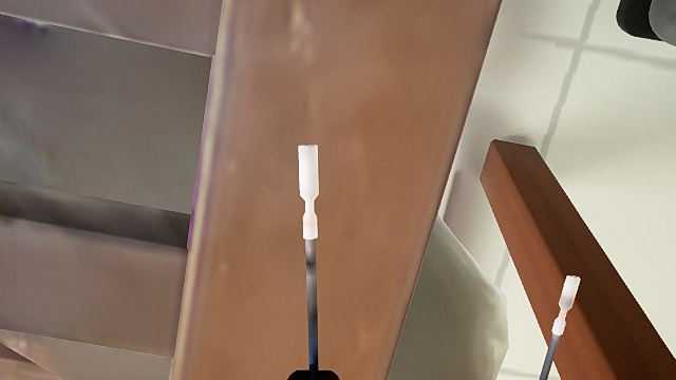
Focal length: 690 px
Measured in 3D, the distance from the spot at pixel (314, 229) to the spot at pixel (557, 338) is 3 in.
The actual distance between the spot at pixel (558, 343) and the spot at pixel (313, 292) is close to 3 in.
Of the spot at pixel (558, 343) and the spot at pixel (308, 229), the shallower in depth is the spot at pixel (308, 229).
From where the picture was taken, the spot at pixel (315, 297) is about 4 in away.
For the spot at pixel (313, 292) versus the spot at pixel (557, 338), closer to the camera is the spot at pixel (313, 292).
